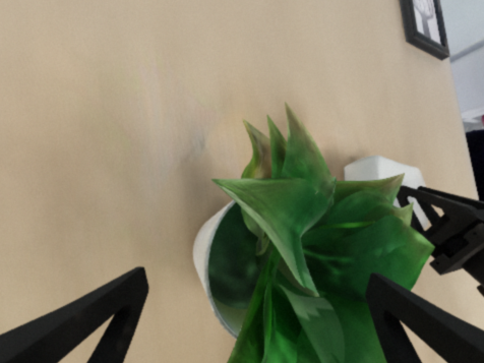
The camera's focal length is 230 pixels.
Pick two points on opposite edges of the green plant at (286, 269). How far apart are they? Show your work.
Actual span ≈ 15.4 cm
Edges: (196, 268), (420, 271)
Span in the image = √((420 − 196)² + (271 − 268)²) = 224 px
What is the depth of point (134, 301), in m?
0.094
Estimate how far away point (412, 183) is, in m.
0.329
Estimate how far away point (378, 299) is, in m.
0.094
